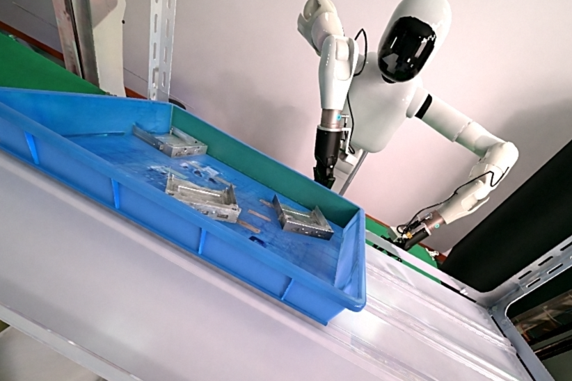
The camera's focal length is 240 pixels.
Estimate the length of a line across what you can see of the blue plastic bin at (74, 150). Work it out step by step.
Actual span ~ 56.4 cm
Edge pixels: (17, 88), (365, 278)
Apparent span = sqrt((365 - 17)**2 + (278 - 88)**2) = 396 px
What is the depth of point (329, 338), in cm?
31.5
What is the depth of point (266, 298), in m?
0.328
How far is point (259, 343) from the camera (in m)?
0.273
